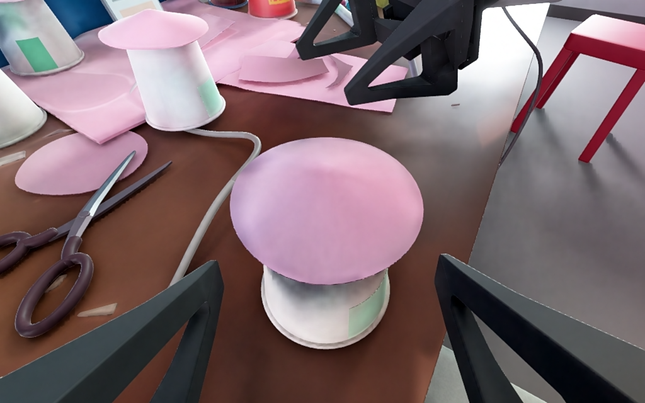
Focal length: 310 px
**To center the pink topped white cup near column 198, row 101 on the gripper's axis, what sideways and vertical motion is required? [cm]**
left 10.5, up 2.5

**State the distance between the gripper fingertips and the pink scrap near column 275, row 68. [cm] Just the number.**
28.3

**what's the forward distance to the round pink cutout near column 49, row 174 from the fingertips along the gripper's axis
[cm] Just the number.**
12.5

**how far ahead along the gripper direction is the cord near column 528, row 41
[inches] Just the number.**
13.2

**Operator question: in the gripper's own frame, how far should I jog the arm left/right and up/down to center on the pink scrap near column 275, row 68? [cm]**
left 5.2, up 3.8

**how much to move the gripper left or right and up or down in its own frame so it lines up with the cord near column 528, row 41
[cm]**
right 25.3, up 6.3

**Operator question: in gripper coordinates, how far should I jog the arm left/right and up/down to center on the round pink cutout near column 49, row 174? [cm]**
left 20.8, down 1.8

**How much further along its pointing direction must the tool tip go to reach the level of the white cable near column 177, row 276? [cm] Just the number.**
3.9

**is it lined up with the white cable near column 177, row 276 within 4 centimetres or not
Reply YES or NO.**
NO

